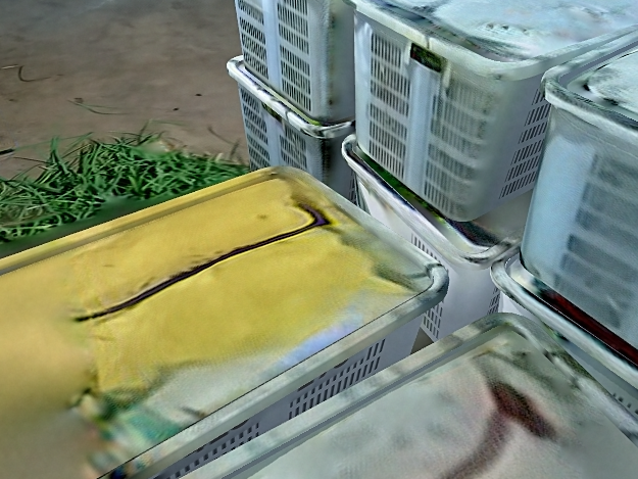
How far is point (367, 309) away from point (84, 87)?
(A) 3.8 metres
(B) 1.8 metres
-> (B)
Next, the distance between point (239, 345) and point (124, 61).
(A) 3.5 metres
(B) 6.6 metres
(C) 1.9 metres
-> (C)
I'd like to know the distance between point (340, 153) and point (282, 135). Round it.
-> 0.2 metres
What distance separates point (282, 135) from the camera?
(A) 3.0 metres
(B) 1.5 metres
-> (B)
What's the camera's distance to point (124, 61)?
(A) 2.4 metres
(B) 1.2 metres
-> (A)
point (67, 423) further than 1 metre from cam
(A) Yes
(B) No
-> (B)
